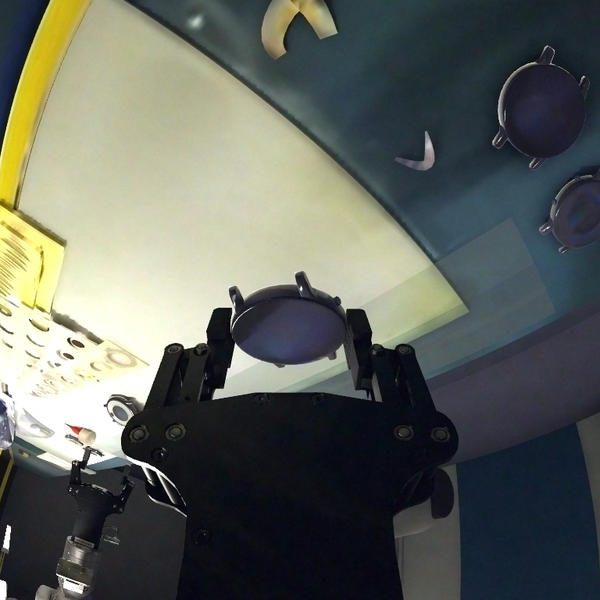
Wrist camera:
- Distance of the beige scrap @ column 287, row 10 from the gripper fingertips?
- It measures 5.4 in.
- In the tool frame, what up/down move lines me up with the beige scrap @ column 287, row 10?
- Move 5.2 in up.
